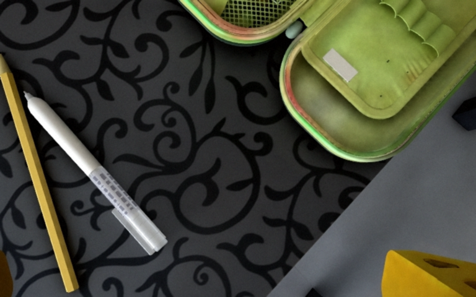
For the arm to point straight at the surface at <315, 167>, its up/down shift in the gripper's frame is 50 mm down.
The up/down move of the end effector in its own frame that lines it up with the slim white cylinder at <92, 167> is 41 mm down.
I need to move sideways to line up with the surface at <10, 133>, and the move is 143 mm left.
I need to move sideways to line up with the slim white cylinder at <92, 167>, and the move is 83 mm left.
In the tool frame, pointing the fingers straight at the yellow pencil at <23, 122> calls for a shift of 131 mm left and 16 mm down.
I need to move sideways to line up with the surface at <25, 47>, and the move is 138 mm left.
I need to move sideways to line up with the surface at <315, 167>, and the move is 65 mm right.
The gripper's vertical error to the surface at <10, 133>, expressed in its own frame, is 25 mm down.
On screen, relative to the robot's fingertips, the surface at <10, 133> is higher.
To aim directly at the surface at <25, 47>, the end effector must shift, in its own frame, up.
